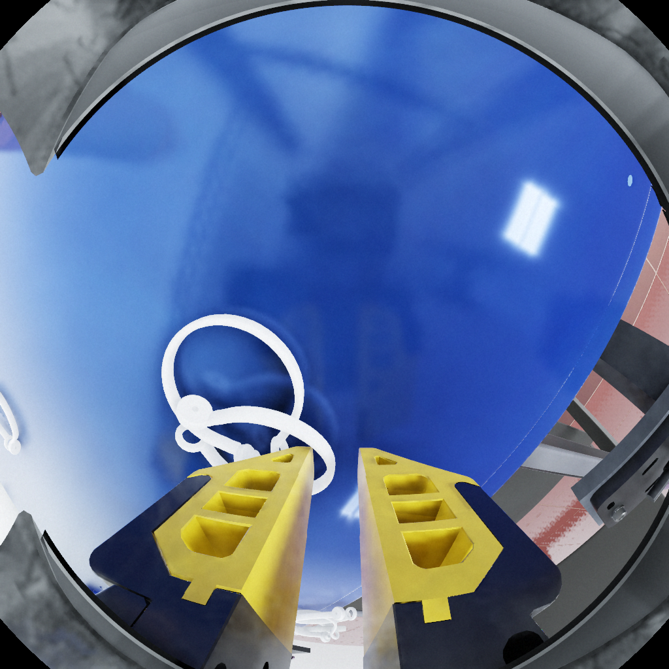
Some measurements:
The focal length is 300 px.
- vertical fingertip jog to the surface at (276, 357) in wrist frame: up 1.3 in
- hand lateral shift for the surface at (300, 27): left 0.4 in
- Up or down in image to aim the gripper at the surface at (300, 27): up
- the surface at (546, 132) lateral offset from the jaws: right 2.4 in
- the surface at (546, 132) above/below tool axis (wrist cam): up 4.1 in
